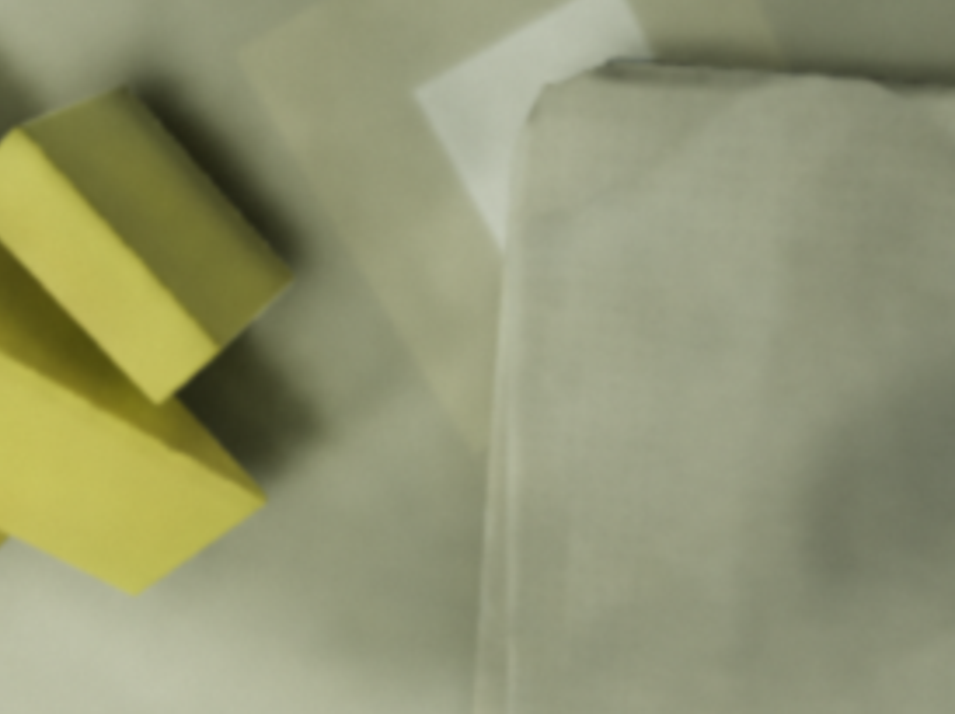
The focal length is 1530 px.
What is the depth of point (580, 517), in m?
0.19
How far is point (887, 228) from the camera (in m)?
0.17
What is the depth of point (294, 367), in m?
0.19
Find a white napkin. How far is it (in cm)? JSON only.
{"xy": [705, 531], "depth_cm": 18.9}
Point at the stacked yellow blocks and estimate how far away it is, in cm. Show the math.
Location: (148, 217)
Endpoints: (24, 122), (230, 341)
Size in the image = sqrt((230 - 24)**2 + (341 - 122)**2) = 301 px
Actual size ~ 2.9 cm
Distance = focal length * actual size / size in the image = 1530 * 2.9 / 301 = 14.7 cm
